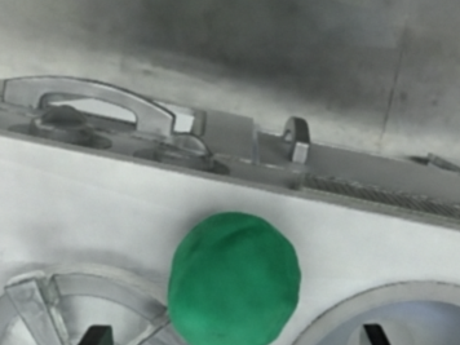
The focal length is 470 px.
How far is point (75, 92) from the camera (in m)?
0.344
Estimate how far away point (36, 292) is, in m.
0.230
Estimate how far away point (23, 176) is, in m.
0.243
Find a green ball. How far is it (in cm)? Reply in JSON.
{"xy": [244, 281], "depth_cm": 19.3}
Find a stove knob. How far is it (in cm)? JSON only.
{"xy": [62, 118], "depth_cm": 28.2}
